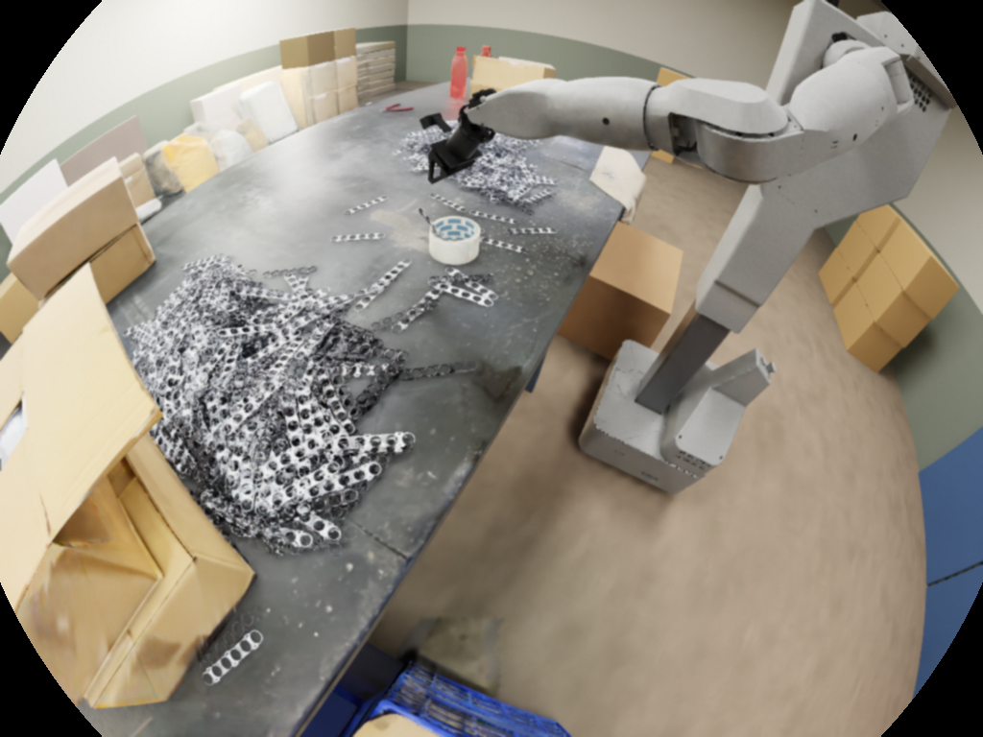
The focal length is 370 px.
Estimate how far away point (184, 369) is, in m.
0.41
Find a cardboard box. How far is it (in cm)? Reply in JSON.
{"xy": [101, 220], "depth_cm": 41.8}
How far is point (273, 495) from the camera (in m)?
0.36
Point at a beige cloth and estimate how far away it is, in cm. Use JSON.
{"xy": [631, 181], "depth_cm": 100.4}
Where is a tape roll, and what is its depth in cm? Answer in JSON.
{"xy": [462, 249], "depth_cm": 63.0}
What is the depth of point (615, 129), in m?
0.38
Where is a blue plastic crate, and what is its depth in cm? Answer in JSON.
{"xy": [442, 712], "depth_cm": 58.5}
